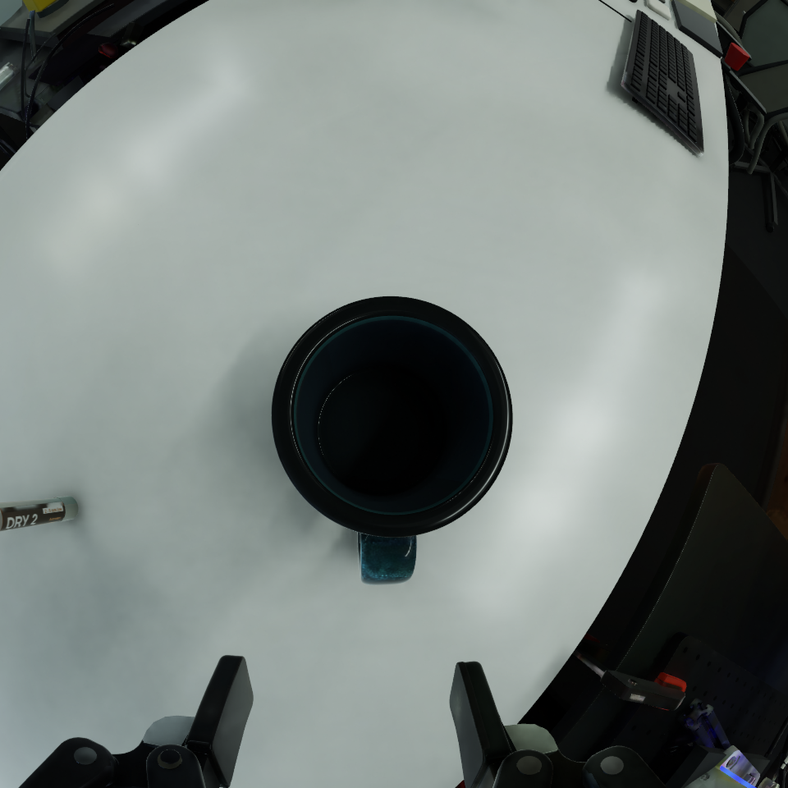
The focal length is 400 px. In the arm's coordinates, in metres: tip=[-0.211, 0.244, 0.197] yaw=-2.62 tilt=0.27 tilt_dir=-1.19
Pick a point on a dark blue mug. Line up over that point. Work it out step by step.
Dark blue mug: at (425, 444)
Going straight down, the gripper lands at: (348, 569)
Offset right in the image ≈ 0.047 m
Offset up in the image ≈ 0.079 m
Image right, in the arm's axes = (cos(yaw), sin(yaw)) = (cos(-2.62), sin(-2.62)) = (-0.867, -0.498)
Image up, in the arm's axes = (-sin(yaw), cos(yaw)) = (0.498, -0.867)
Move = offset right × image right + offset up × image up = 0.047 × (-0.867, -0.498) + 0.079 × (0.498, -0.867) = (-0.001, -0.092) m
Goal = tip + move = (-0.211, 0.244) + (-0.001, -0.092) = (-0.212, 0.152) m
Distance to move = √((-0.001)² + (-0.092)²) = 0.092 m
Lined up to begin with (within 0.02 m)? 0.092 ≥ 0.02, so no
